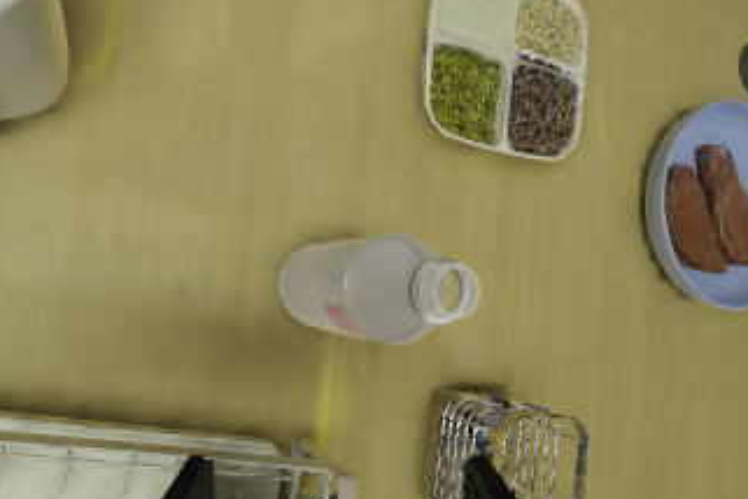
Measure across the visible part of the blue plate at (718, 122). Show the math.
Physical size ≈ 21.1 cm
Edge pixels: (725, 100), (725, 310)
Size in the image = 310 − 100 = 210 px
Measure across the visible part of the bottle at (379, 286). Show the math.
Physical size ≈ 5.8 cm
Edge pixels: (379, 236), (379, 342)
Size in the image = 342 − 236 = 106 px
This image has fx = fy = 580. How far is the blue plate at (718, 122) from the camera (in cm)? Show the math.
Depth = focal length × physical size ÷ size in the image = 580 × 21.1 ÷ 210 = 58.3 cm
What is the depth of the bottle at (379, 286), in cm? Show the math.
Depth = focal length × physical size ÷ size in the image = 580 × 5.8 ÷ 106 = 31.7 cm
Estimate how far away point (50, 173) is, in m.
0.39
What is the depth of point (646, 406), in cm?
57.9
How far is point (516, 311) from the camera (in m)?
0.52
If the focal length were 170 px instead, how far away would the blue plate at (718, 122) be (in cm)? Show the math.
Depth = focal length × physical size ÷ size in the image = 170 × 21.1 ÷ 210 = 17.1 cm
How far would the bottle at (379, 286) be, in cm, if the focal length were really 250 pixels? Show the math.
Depth = focal length × physical size ÷ size in the image = 250 × 5.8 ÷ 106 = 13.7 cm
